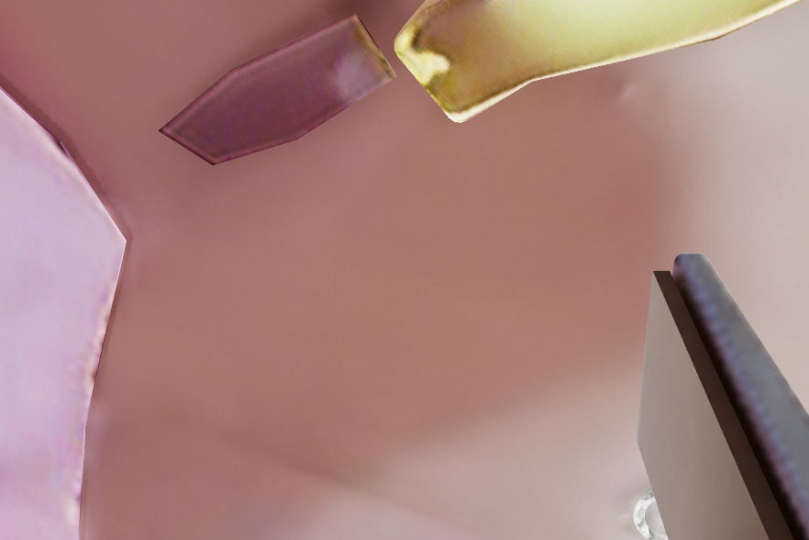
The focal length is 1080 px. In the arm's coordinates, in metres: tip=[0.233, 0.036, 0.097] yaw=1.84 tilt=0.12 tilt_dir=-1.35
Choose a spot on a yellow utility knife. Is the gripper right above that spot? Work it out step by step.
Yellow utility knife: at (502, 28)
Going straight down, the gripper lands at: (421, 7)
Offset right in the picture ≈ 0.021 m
Offset up in the picture ≈ -0.004 m
Picture right, in the arm's axes = (cos(yaw), sin(yaw)) = (cos(1.84), sin(1.84)) = (-0.266, 0.964)
Picture up, in the arm's axes = (-sin(yaw), cos(yaw)) = (-0.964, -0.266)
Move = offset right × picture right + offset up × picture up = 0.021 × (-0.266, 0.964) + (-0.004) × (-0.964, -0.266) = (-0.002, 0.021) m
Goal = tip + move = (0.233, 0.036) + (-0.002, 0.021) = (0.231, 0.057) m
Distance to move = √((-0.002)² + 0.021²) = 0.021 m
Lined up (within 0.02 m)? 0.021 ≥ 0.02, so no
